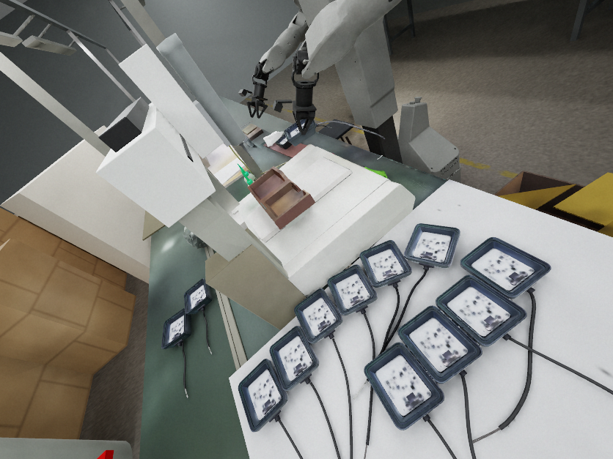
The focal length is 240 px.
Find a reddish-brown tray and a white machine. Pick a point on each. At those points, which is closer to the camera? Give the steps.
Reddish-brown tray: at (294, 206), depth ≈ 66.3 cm
White machine: at (172, 146), depth ≈ 36.2 cm
Compare the depths: 36.2 < 66.3
Answer: white machine
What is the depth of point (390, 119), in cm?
124.8
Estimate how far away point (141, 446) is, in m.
0.70
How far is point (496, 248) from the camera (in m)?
0.56
